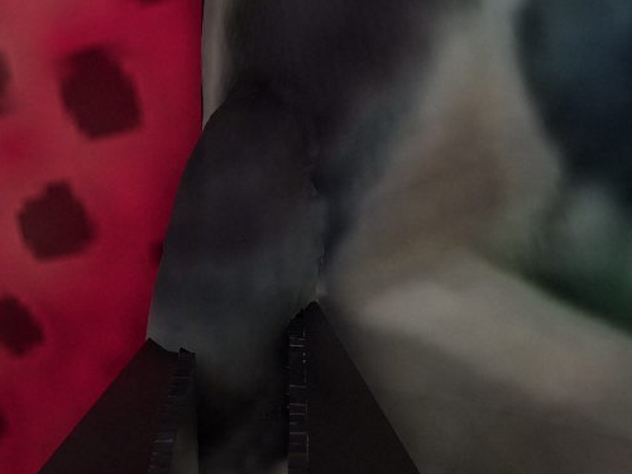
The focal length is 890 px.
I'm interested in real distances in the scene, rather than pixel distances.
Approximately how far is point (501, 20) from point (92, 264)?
4.4 centimetres

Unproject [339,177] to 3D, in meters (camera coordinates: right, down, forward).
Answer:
(0.002, -0.005, 0.070)

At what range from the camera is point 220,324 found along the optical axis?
61 mm

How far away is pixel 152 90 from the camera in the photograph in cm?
7.8

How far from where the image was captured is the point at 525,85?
0.063 metres

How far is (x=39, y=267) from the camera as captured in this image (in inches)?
3.41

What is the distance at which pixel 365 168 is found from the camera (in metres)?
0.069

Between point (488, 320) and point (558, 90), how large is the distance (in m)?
0.017

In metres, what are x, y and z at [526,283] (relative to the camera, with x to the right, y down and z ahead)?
(0.015, 0.003, 0.065)

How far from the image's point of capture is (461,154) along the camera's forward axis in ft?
0.215

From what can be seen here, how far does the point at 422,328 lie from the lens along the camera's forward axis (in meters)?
0.069

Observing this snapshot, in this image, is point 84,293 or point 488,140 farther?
point 84,293

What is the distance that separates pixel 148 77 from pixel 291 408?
0.121 feet

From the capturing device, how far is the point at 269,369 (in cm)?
6.4

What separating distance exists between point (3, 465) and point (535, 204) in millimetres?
62

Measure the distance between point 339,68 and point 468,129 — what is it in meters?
0.011

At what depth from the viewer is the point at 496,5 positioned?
2.45 inches

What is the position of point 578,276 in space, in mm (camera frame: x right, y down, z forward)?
(18, 3, 63)
